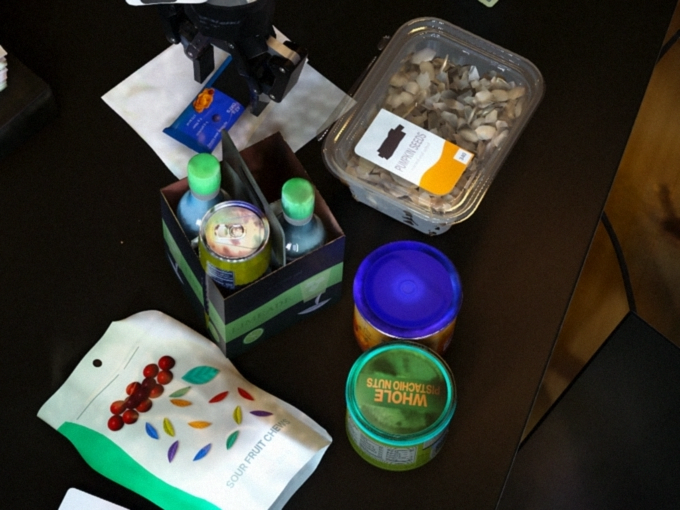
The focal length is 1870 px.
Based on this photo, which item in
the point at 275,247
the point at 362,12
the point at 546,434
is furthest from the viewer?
the point at 546,434

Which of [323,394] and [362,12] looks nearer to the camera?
[323,394]

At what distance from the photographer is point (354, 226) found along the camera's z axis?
1.61 m

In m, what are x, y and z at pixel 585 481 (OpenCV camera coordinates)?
(0.238, 0.220, 1.809)

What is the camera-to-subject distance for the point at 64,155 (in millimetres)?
1632

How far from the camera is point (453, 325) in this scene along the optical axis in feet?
5.00

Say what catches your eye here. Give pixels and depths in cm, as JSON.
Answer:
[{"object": "blue lid", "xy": [400, 282], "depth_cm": 150.9}, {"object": "metal can", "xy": [242, 263], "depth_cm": 142.4}, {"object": "white package", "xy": [204, 437], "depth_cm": 147.2}, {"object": "clear lid", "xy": [430, 163], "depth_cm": 156.1}, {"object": "clear plastic food container", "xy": [388, 208], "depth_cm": 158.8}, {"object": "teal-rimmed lid", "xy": [400, 374], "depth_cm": 146.9}]

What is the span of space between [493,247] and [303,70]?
243 millimetres

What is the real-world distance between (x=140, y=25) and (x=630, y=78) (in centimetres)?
44.7

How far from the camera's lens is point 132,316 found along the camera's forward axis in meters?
1.55

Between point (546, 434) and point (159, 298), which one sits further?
point (546, 434)

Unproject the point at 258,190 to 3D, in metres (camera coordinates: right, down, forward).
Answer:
(-0.062, -0.049, 1.428)

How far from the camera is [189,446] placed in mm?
1470

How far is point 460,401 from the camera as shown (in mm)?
1530

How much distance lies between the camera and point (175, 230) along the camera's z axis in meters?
1.50

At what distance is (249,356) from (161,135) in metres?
0.23

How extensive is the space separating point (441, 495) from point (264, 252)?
0.805 ft

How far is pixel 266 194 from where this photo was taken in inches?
62.64
